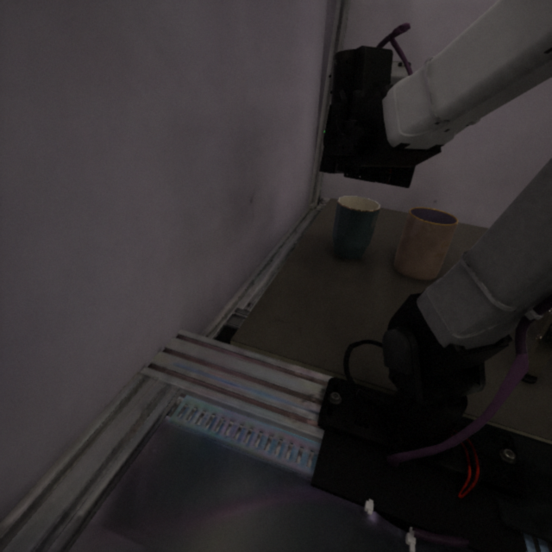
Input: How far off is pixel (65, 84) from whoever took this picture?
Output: About 251 millimetres.
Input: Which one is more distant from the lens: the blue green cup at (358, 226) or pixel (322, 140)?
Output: It would be pixel (322, 140).
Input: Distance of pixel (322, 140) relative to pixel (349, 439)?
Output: About 850 millimetres apart.
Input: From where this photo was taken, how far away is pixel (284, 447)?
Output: Maybe 351 millimetres.
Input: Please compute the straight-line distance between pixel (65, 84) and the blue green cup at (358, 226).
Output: About 513 millimetres.
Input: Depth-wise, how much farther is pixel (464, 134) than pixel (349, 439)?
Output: I'd say 539 millimetres.
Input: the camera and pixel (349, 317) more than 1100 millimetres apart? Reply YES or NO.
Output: NO.
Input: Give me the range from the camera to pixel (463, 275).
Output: Estimated at 266 millimetres.
